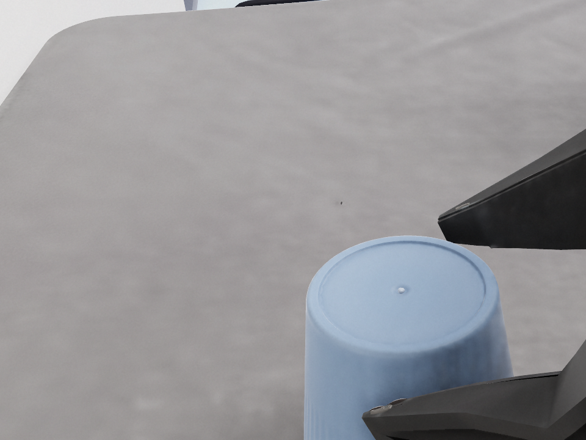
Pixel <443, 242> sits 28.0 centimetres from the camera.
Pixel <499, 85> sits 68.9 centimetres from the camera.
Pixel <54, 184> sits 63.9 centimetres from the camera.
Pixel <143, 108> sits 72.6 centimetres from the camera.
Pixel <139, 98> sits 74.3 centimetres from the camera.
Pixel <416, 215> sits 55.6 centimetres from the camera.
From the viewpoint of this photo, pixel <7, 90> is 80.8 centimetres away.
